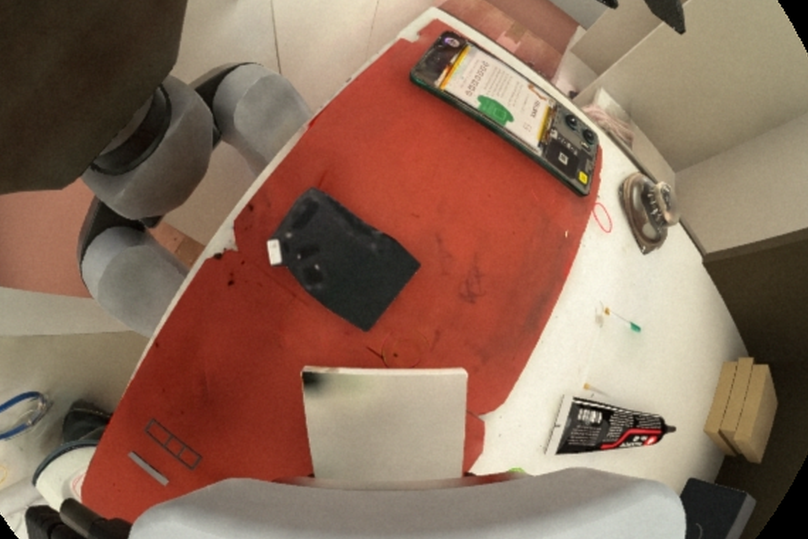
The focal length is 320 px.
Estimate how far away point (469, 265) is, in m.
0.190
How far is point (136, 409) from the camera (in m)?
0.136
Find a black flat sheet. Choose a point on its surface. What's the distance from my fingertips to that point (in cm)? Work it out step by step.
Where the fingertips would meet: at (388, 478), depth ≈ 11.6 cm
Black flat sheet: at (348, 271), depth ≈ 17.3 cm
Ahead = object depth − fingertip depth = 17.3 − 11.6 = 5.7 cm
Right of the fingertips ≈ -2.2 cm
Down from the fingertips ≈ -8.8 cm
Total distance = √(ahead² + right² + down²) = √(5.7² + (-2.2)² + (-8.8)²) = 10.7 cm
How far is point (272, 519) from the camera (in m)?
0.015
